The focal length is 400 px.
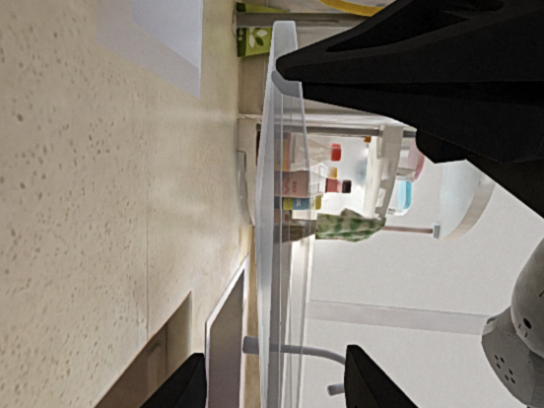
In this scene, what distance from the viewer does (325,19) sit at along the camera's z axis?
733mm

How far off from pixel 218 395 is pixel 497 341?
0.859m

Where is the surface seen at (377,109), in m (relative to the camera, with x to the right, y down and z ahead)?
(0.032, -0.028, 0.122)

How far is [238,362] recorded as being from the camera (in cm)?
110.3

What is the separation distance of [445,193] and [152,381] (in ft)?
2.651

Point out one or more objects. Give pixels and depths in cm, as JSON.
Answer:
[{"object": "green cloth", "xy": [347, 221], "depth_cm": 93.5}, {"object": "yellow hose", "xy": [371, 10], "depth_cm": 70.3}, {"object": "black capped bottle", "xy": [319, 184], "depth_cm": 91.2}, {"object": "clear plastic lid", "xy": [283, 171], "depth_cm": 7.6}]

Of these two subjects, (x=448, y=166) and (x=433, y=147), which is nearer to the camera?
(x=433, y=147)

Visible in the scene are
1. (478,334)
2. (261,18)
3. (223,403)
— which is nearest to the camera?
(261,18)

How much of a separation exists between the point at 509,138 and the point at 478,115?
1.2 cm

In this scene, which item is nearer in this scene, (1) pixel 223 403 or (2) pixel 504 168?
(2) pixel 504 168

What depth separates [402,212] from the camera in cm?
97.5

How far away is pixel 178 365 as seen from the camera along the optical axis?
61.3 centimetres

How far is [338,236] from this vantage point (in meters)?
0.963

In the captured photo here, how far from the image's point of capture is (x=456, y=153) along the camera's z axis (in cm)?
17.5

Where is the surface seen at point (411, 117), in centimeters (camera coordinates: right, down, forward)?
(4.2, -2.6, 12.2)

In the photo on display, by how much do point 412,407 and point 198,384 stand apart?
52mm

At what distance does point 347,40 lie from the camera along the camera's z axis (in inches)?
5.08

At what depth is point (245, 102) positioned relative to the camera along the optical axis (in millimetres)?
857
